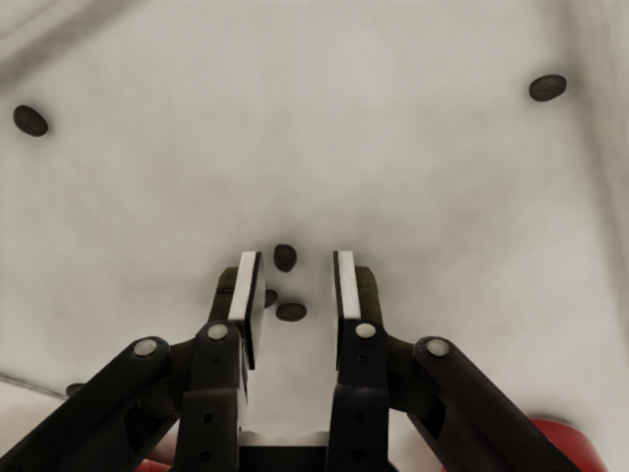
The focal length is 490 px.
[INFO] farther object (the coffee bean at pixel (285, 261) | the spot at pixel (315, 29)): coffee bean at pixel (285, 261)
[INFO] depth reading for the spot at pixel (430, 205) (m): 0.175
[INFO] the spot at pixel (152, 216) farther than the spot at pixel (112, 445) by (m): 0.058
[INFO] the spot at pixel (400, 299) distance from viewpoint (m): 0.198
